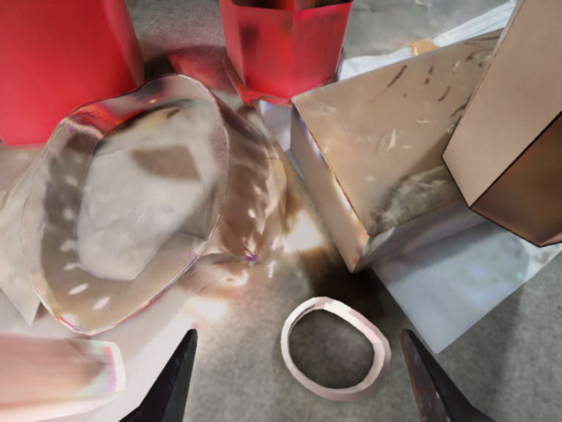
1. Guess how far the spot at (30, 0) is from the lens.
about 11.2 in
2. Can you tell how far the large brown block @ (406, 125) is from the camera?
about 12.8 in
3. Looking at this photo, what's the depth of the wide brown ring @ (246, 203)?
about 13.1 in
4. I'm wondering how far the spot at (30, 0) is from the wide brown ring @ (246, 203).
about 10.2 in
5. Measure how far the large brown block @ (406, 125) and the spot at (509, 164) are from each other.
about 4.7 in
6. Of the spot at (553, 105) and the spot at (383, 177), which one is farther from the camera?
the spot at (383, 177)
7. Out of the spot at (509, 164) and the spot at (378, 183), which is closer in?
the spot at (509, 164)
